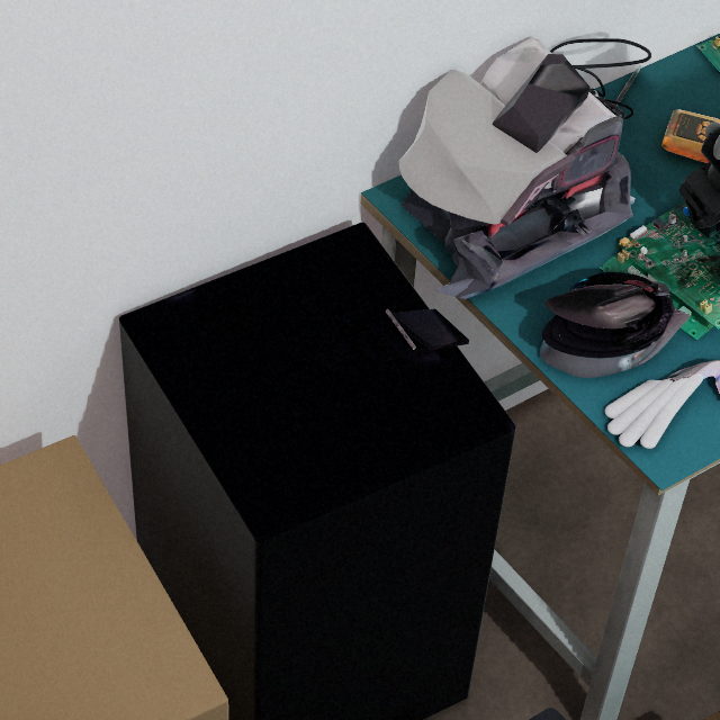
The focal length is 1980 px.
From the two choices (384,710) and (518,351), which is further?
(384,710)

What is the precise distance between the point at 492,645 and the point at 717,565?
41.0 cm

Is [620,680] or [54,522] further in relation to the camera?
[620,680]

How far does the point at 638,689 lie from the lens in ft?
10.222

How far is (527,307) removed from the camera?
2.622 metres

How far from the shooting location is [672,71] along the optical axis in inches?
114.80

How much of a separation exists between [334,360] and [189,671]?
447 mm

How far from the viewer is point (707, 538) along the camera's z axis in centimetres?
329.7

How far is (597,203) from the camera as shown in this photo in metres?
2.683

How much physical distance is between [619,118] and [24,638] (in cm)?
101.6

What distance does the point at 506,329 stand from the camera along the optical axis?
2.598 m

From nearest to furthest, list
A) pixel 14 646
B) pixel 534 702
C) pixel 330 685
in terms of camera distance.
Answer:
pixel 14 646, pixel 330 685, pixel 534 702

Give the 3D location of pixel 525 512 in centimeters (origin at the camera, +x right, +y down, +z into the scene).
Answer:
(27.7, 25.5, 331.4)

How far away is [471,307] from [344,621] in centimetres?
45.8

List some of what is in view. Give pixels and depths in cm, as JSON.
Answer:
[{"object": "white glove", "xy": [639, 407], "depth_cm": 251.0}, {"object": "charger", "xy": [545, 90], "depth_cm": 257.9}, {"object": "black power cord", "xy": [591, 41], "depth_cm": 274.5}, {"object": "light grey angular block", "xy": [477, 179], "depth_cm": 255.2}]

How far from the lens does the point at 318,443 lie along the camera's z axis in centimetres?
249.9

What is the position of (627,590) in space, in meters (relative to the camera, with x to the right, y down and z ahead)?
(0.366, 0.315, 2.717)

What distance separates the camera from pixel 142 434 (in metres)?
2.739
